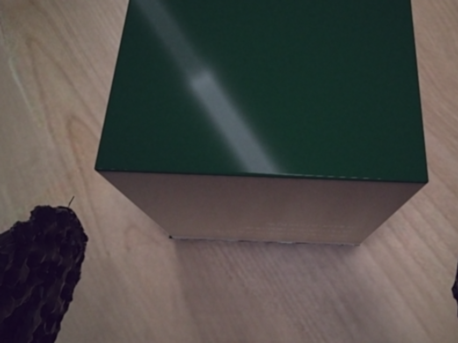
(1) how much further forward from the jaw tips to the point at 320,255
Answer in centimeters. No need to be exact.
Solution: The point at 320,255: 4 centimeters.
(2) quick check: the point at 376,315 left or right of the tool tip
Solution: right
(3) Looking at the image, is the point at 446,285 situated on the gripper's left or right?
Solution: Right!
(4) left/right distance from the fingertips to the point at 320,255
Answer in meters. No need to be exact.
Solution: For the point at 320,255: 0.02 meters right.
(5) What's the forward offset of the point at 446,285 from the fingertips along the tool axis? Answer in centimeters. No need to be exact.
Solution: About 3 centimeters along the axis.
